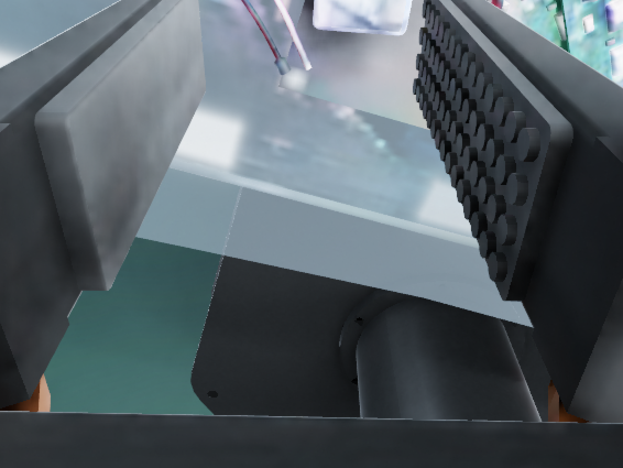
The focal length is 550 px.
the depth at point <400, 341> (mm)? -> 506mm
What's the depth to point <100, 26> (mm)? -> 70mm
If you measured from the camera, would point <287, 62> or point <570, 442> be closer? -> point <570, 442>
